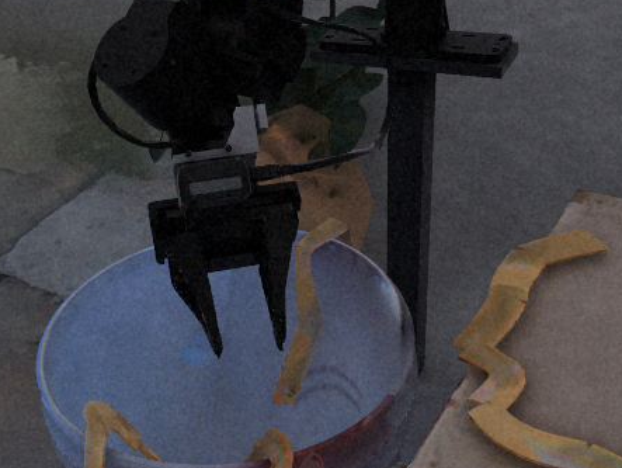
Can you tell how far the spot at pixel [156, 387] is from the camera in cm? Roughly is fine. Number only. Answer: 79
Which sits closer to the camera, the spot at pixel [462, 37] or the spot at pixel [260, 465], in this frame? Answer: spot at pixel [260, 465]
What's the camera depth reading for the spot at pixel [298, 241] in cm? Roughly is fine. Number only. Answer: 74
Find the depth of the spot at pixel [441, 17]. Answer in cm. Roughly is fine. Number only. Answer: 83
What's the camera depth reading for the spot at pixel [237, 287] in cm? Roughly is fine. Number only. Answer: 78
Depth of the spot at pixel [392, 183] from the viewer in cm? Roughly is fine. Number only. Answer: 93
